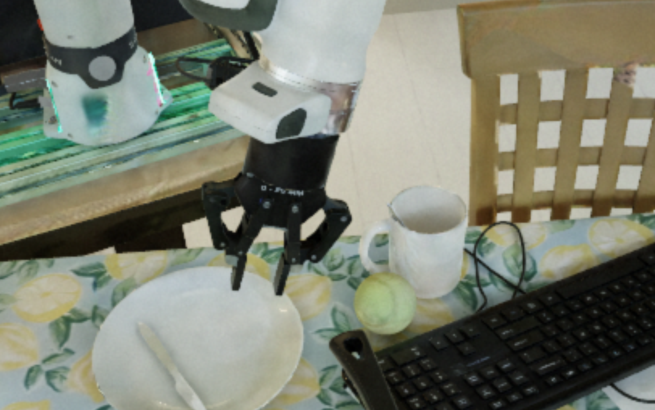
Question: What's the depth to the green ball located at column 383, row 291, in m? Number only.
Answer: 0.849

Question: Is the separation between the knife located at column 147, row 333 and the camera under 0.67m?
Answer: nope

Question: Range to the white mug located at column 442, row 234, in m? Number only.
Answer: 0.860

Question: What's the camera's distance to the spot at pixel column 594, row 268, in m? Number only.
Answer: 0.928

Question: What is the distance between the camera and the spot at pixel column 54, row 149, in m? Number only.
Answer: 1.175

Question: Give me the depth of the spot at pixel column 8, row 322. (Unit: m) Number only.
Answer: 0.920

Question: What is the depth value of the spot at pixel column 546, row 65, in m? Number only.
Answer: 1.057

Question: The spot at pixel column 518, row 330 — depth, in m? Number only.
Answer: 0.842

